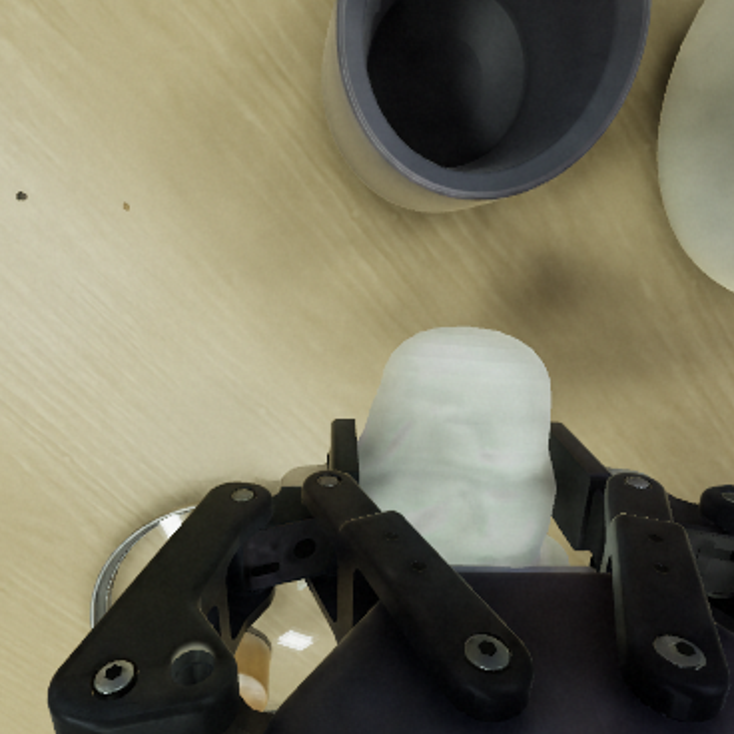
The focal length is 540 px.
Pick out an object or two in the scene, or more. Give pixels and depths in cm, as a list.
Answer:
- dark grey vessel (419, 42): 22.0 cm

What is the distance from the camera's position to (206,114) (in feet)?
0.752

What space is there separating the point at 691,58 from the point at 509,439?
178 millimetres

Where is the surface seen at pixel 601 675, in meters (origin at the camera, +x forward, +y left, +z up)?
(0.073, -0.032, -0.043)

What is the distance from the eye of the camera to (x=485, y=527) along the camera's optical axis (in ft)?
0.437

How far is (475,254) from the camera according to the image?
0.254 meters

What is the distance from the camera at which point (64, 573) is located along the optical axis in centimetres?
28.9

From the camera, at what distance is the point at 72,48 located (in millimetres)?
219

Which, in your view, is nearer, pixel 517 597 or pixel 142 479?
pixel 517 597

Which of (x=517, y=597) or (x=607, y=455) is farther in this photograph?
(x=607, y=455)

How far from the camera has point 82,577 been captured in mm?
291

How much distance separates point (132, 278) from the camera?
9.67 inches

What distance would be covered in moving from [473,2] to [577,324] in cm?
14.0

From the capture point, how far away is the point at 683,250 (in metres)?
0.260

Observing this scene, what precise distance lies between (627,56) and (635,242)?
0.111m

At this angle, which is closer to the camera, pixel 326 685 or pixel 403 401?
pixel 326 685

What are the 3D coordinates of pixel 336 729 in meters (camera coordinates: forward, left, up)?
(0.063, 0.004, -0.045)

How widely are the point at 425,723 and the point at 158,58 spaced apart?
245 millimetres
